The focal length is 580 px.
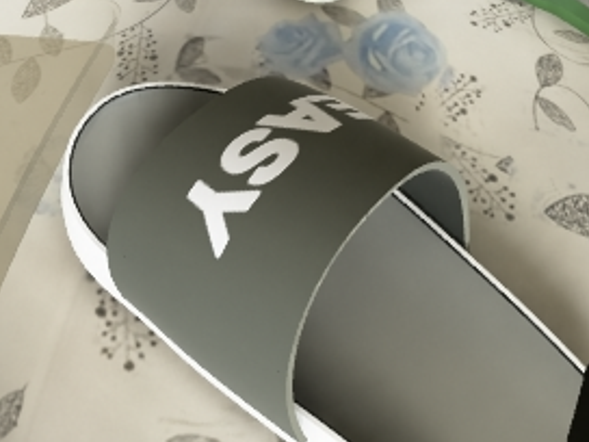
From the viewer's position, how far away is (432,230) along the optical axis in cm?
22.1

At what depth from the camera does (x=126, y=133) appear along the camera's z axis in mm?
233

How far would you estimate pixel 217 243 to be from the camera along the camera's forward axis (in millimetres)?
163

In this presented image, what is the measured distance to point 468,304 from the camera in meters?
0.21

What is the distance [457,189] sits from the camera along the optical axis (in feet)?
0.62

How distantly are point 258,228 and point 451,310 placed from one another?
91 millimetres

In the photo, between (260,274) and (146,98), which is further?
(146,98)

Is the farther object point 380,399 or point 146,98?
point 146,98

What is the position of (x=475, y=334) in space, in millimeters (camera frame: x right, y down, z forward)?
(67, 40, 204)

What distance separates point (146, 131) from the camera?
0.24m

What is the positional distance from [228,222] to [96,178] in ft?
0.29

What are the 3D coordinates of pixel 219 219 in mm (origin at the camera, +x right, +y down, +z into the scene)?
(-21, 0, 164)

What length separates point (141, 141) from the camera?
23.4 centimetres

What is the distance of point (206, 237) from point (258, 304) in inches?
1.01

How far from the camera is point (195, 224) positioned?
168 millimetres

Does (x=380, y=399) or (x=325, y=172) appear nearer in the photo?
(x=325, y=172)

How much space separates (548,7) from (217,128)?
262 millimetres

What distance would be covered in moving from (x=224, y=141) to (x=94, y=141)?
0.256 feet

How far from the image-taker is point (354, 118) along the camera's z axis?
0.18 m

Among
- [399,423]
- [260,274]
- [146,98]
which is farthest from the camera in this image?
[146,98]

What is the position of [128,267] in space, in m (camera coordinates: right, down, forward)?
(-0.055, 0.015, 0.188)

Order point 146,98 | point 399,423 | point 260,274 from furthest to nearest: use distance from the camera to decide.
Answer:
point 146,98 > point 399,423 > point 260,274

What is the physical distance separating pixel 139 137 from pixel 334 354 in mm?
119
